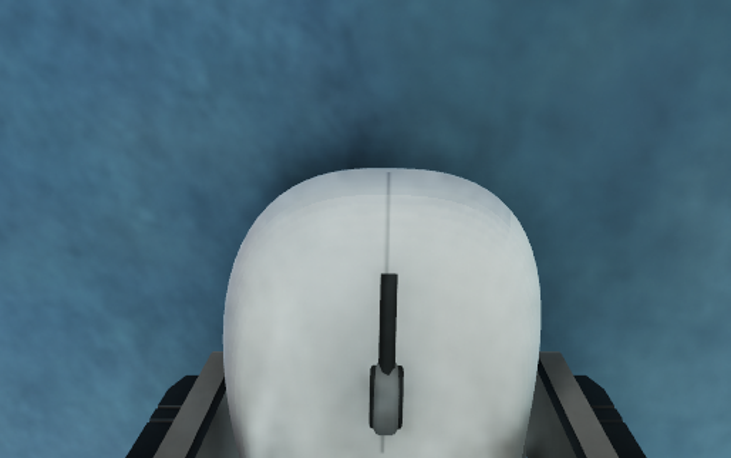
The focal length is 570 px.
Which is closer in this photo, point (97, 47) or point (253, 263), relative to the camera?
point (253, 263)

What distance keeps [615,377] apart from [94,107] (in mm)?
144

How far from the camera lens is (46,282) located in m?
0.143

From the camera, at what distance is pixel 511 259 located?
9.6 cm

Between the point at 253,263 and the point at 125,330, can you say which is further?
the point at 125,330

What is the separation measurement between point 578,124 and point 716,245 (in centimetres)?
4.7

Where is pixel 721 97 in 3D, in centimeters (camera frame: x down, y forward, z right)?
(-3.0, 12.7, 8.1)

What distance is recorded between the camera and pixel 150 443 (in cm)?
9.8

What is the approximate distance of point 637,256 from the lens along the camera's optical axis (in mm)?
138

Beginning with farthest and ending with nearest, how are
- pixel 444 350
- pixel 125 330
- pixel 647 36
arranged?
pixel 125 330 → pixel 647 36 → pixel 444 350

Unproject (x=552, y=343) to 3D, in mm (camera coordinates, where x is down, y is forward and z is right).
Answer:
(30, 145, 49)

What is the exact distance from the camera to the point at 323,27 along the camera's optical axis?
0.410 feet

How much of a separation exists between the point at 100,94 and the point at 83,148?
0.013 m

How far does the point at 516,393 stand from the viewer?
9.5cm

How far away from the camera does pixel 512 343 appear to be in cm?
9.4

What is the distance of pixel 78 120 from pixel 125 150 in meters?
0.012

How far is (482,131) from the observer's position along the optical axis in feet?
0.427
